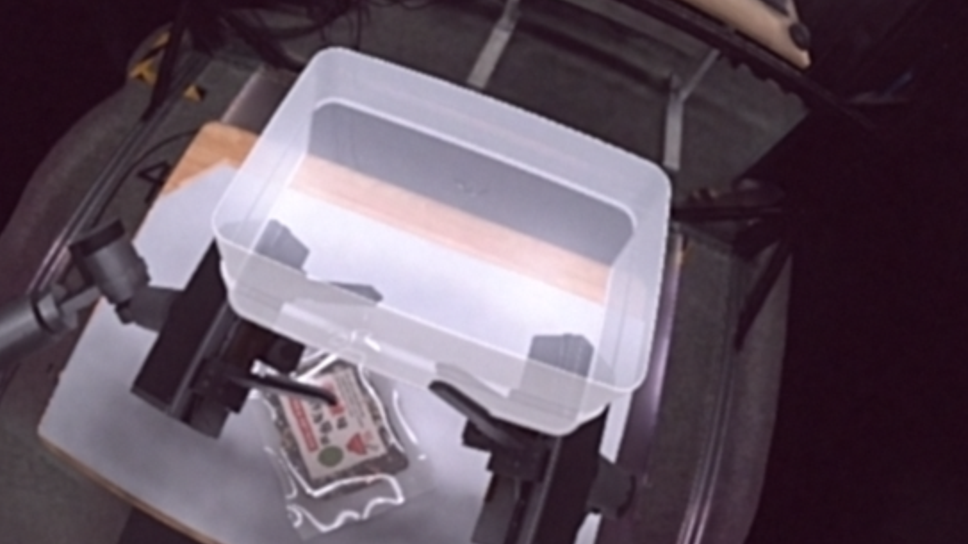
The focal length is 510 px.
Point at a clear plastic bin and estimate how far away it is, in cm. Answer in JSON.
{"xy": [512, 238], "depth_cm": 22.8}
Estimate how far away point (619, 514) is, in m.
0.416
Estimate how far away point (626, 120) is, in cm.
177.4
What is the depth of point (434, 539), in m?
0.561
